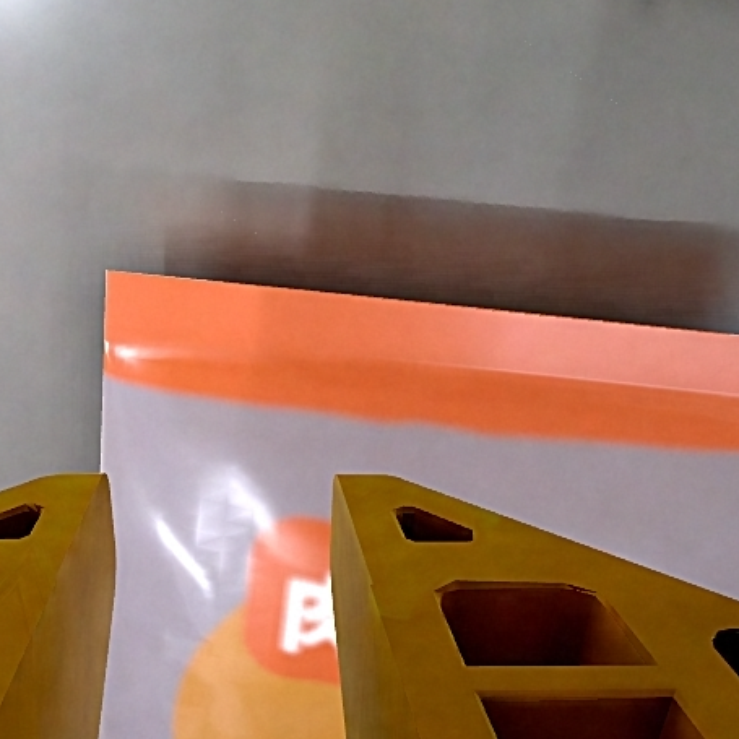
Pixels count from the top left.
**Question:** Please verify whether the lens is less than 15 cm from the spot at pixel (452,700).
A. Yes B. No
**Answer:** A

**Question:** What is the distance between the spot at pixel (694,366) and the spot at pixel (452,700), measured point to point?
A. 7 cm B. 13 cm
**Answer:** B

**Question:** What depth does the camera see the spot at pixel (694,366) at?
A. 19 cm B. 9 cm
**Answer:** A

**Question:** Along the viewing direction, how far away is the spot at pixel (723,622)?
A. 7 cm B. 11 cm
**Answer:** A

